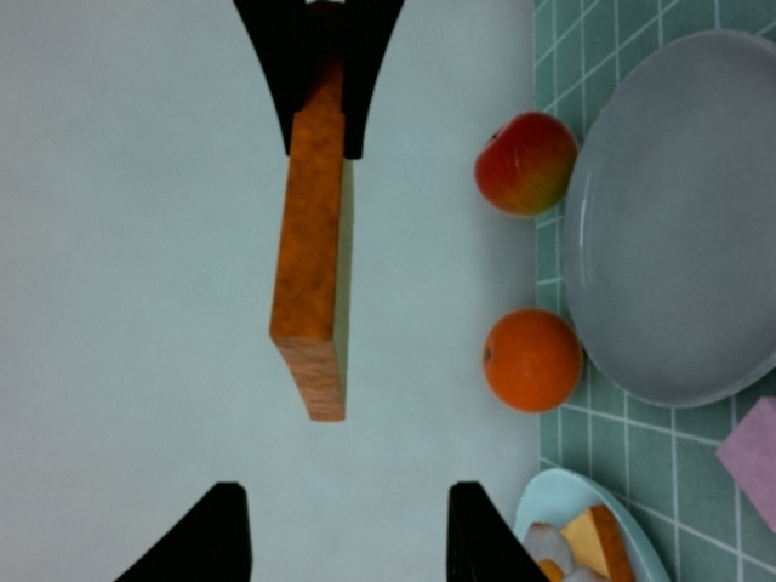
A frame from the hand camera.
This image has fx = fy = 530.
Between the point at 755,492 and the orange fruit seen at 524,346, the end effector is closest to the point at 755,492.
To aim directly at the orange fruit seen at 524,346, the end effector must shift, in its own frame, down.
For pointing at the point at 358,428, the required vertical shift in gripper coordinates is down.
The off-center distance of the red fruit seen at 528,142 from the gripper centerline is 0.100 m to the right.
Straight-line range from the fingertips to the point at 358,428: 0.306 m.
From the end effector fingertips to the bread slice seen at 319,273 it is 0.056 m.
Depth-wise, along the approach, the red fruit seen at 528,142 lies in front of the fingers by 0.271 m.
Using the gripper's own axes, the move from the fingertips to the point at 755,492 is 0.144 m to the right, 0.053 m down and 0.077 m forward.
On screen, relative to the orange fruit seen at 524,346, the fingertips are lower.
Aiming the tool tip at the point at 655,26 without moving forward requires 0.164 m to the right and 0.134 m up.
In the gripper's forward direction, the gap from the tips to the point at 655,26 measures 0.252 m.
